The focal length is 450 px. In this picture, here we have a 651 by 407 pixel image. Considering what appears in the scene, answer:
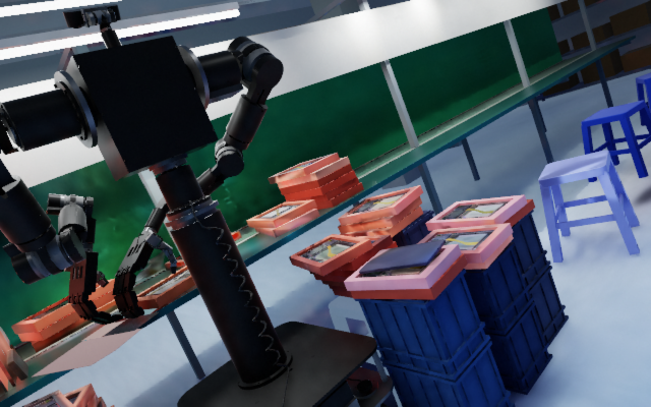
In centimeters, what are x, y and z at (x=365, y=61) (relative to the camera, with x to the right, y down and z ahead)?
(23.6, -83.3, 262.2)

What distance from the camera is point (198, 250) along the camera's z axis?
136.3 cm

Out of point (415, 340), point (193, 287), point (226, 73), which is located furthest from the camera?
point (193, 287)

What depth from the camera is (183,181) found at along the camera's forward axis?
1.364 meters

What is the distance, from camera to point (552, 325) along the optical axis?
1755 millimetres

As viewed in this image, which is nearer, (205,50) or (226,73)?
(226,73)

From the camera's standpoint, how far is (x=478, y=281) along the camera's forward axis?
1466 mm

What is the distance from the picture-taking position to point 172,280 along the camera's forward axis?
170.7 cm

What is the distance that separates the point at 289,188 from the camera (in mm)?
2175

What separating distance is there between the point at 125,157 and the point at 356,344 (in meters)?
0.903

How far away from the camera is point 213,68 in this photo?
145.3cm

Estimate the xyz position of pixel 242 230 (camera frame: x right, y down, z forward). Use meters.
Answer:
(-0.448, 0.146, 2.413)

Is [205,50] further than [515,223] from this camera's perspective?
Yes

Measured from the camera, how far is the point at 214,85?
4.825 feet

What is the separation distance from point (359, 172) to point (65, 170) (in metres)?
1.647

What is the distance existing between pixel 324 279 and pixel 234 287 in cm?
50.2

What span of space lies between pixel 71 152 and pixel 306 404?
4.050ft

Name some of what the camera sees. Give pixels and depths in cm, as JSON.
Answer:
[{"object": "closed dark tablet", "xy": [389, 259], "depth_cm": 148.5}, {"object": "tray", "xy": [307, 192], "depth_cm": 207.6}, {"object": "blue stool", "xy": [543, 181], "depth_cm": 220.7}]
